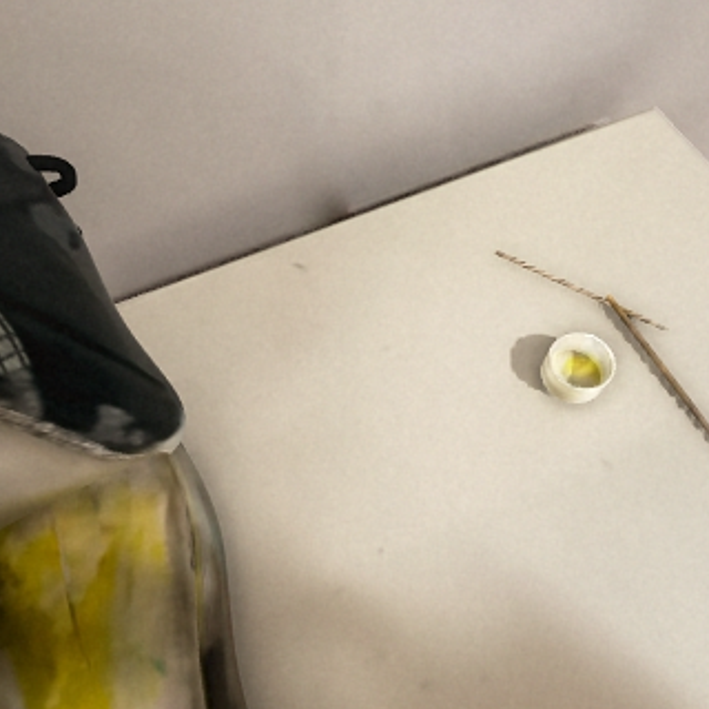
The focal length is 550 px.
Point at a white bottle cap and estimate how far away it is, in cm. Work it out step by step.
Location: (566, 371)
Edge pixels: (551, 392), (602, 341)
Apparent size = √((602 − 551)² + (392 − 341)²) = 72 px
Actual size ≈ 3.5 cm
Distance = focal length × actual size ÷ apparent size = 550 × 3.5 ÷ 72 = 26.7 cm
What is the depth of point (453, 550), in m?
0.241
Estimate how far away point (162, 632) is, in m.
0.209
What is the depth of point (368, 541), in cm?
24.3
